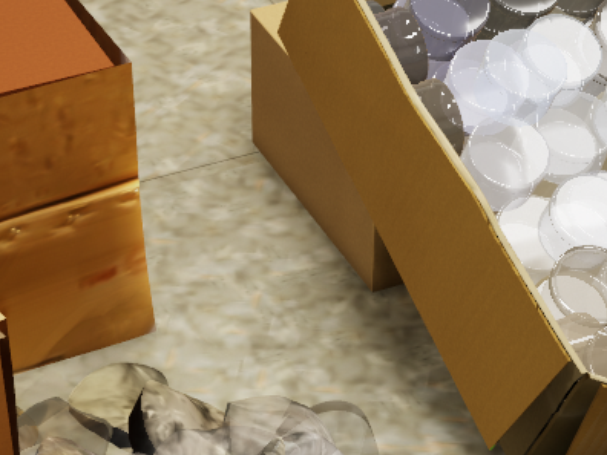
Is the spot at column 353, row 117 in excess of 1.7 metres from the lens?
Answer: yes
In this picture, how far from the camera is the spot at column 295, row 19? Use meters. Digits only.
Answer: 3.11
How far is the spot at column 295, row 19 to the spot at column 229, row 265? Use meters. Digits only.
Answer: 0.37
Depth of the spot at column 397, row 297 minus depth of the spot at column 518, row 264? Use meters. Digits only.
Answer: 0.45
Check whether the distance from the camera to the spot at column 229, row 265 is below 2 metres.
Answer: no
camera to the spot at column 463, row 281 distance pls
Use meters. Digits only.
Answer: 2.92
